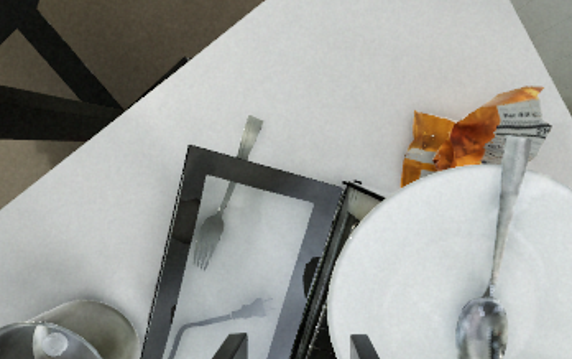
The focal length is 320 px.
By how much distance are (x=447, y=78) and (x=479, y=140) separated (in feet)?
0.345

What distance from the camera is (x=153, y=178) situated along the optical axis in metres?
0.410

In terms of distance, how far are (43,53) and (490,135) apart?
124.6 centimetres

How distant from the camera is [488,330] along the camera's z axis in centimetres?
17.8

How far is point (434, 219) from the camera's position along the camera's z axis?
7.14 inches

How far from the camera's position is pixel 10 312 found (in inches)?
17.16

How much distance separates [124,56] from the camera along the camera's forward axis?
116.3 cm

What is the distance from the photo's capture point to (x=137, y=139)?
0.408 metres

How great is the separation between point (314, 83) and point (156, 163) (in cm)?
21.4

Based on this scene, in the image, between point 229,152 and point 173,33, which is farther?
point 173,33

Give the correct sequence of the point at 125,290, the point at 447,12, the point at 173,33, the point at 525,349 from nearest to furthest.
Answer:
the point at 525,349, the point at 447,12, the point at 125,290, the point at 173,33

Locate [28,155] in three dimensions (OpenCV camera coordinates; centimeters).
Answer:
(-88.4, -6.6, 121.1)

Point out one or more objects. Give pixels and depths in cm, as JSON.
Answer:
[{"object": "saucepan", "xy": [99, 349], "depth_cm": 35.2}, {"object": "silver utensil", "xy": [479, 349], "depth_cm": 17.6}]

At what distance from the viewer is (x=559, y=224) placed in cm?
17.0

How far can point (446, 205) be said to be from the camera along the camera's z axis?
17.8 centimetres

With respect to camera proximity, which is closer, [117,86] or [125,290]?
[125,290]

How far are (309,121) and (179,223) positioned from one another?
18.9cm

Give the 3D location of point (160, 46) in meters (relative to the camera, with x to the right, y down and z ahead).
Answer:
(-0.402, -0.422, 1.152)
